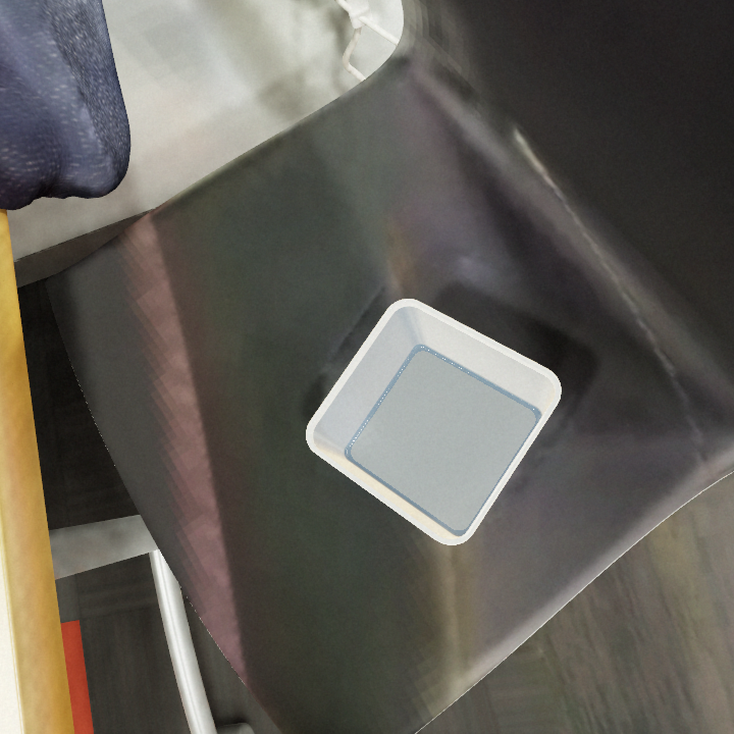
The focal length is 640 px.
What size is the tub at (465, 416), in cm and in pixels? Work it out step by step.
Real span ≈ 13.3 cm
Opposite edges: (351, 360), (514, 469)
Span in pixels = √((514 - 351)² + (469 - 360)²) = 196 px
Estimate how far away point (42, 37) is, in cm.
31.1
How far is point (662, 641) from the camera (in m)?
0.798
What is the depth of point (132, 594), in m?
1.034
